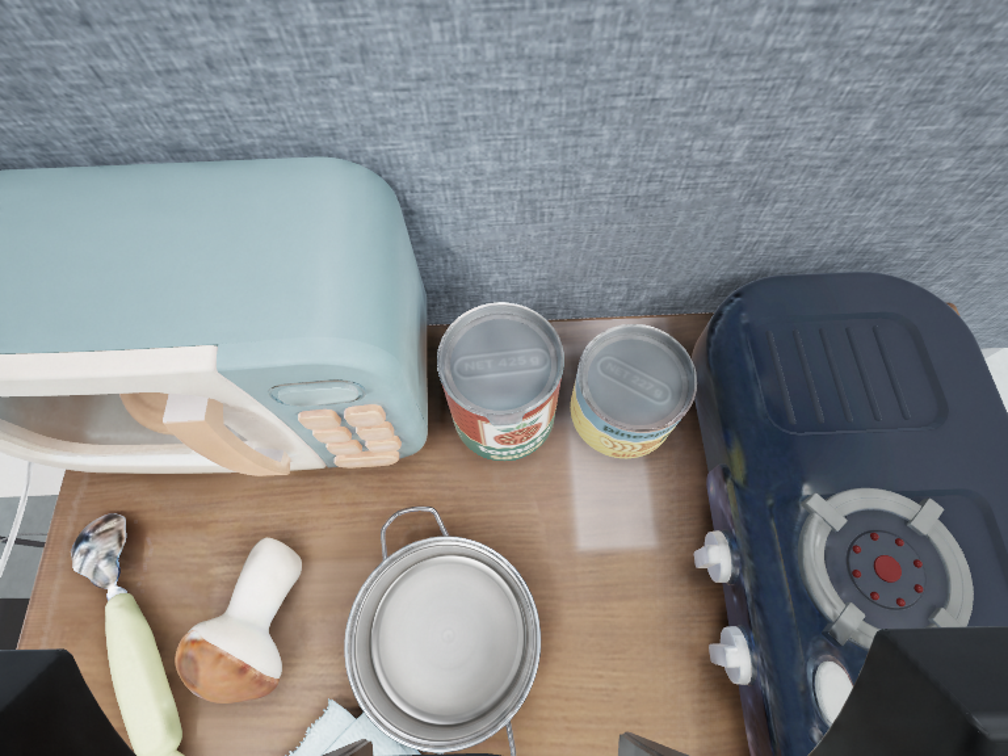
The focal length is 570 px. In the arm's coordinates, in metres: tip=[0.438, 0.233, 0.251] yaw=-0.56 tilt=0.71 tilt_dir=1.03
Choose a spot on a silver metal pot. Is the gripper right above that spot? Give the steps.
Silver metal pot: pixel (478, 637)
Going straight down, the gripper lands at: (508, 684)
Offset right in the image ≈ -0.016 m
Offset up in the image ≈ 0.024 m
Image right, in the arm's axes = (cos(yaw), sin(yaw)) = (cos(-0.56), sin(-0.56)) = (0.847, -0.531)
Image up, in the arm's axes = (-sin(yaw), cos(yaw)) = (0.531, 0.847)
Move = offset right · image right + offset up · image up = -0.016 · (0.847, -0.531) + 0.024 · (0.531, 0.847) = (-0.001, 0.029) m
Target = tip + move = (0.438, 0.233) + (-0.001, 0.029) = (0.437, 0.262) m
Distance to move = √((-0.001)² + 0.029²) = 0.029 m
Lined up (within 0.02 m)? 0.029 ≥ 0.02, so no
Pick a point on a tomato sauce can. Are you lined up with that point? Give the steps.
Tomato sauce can: pixel (494, 349)
Going straight down, the gripper lands at: (508, 684)
Offset right in the image ≈ -0.002 m
Offset up in the image ≈ 0.164 m
Image right, in the arm's axes = (cos(yaw), sin(yaw)) = (cos(-0.56), sin(-0.56)) = (0.847, -0.531)
Image up, in the arm's axes = (-sin(yaw), cos(yaw)) = (0.531, 0.847)
Move = offset right · image right + offset up · image up = -0.002 · (0.847, -0.531) + 0.164 · (0.531, 0.847) = (0.085, 0.140) m
Target = tip + move = (0.438, 0.233) + (0.085, 0.140) = (0.523, 0.373) m
Distance to move = √(0.085² + 0.140²) = 0.164 m
Lined up (within 0.02 m)? 0.164 ≥ 0.02, so no
